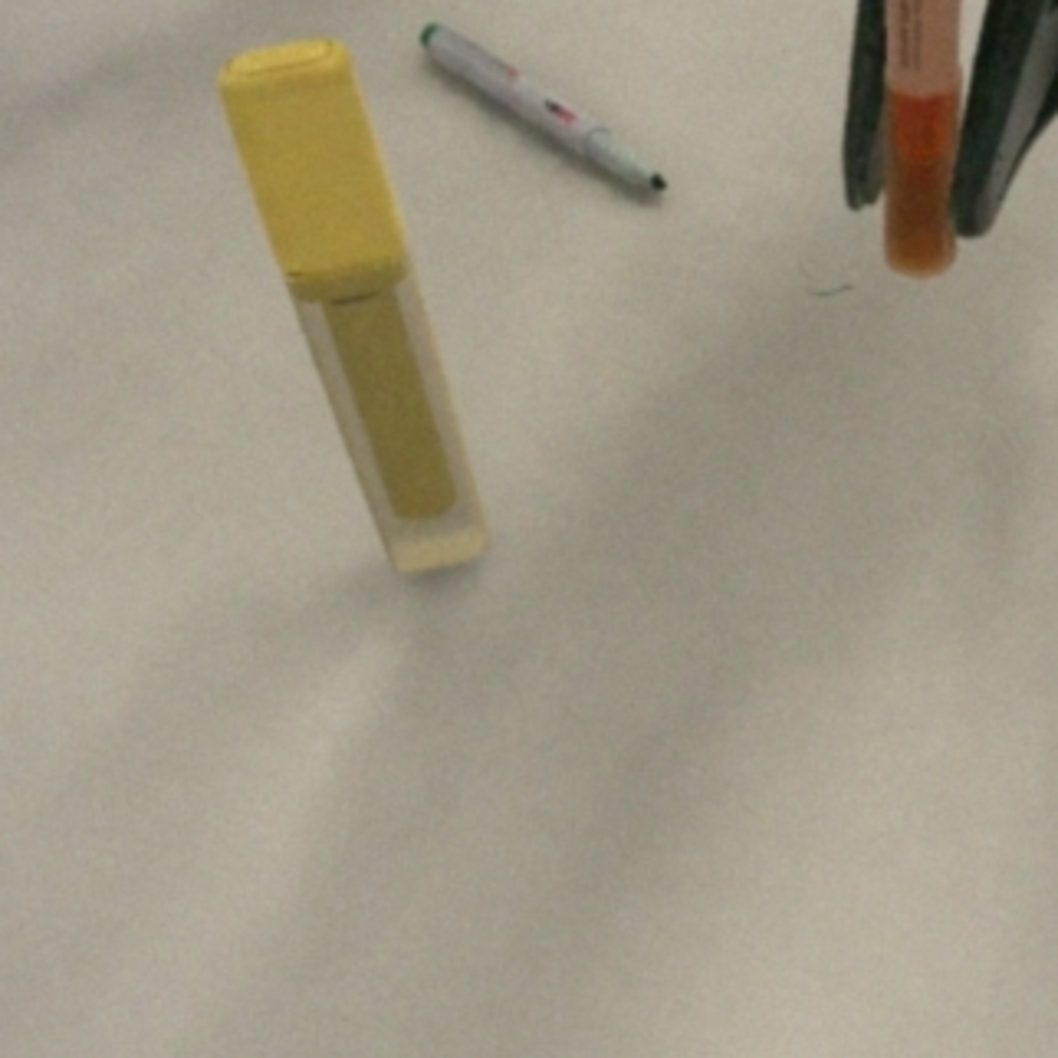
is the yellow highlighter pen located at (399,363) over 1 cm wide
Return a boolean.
true

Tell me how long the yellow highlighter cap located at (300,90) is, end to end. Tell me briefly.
It comes to about 4.1 cm.

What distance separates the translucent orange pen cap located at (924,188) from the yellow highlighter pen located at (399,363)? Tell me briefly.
Straight line: 11.0 cm.

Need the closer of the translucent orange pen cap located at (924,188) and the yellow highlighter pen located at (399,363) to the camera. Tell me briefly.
I'd say the translucent orange pen cap.

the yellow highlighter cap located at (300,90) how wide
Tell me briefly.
2.4 cm, roughly.

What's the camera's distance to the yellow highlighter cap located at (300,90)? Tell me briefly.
Roughly 28.7 cm.

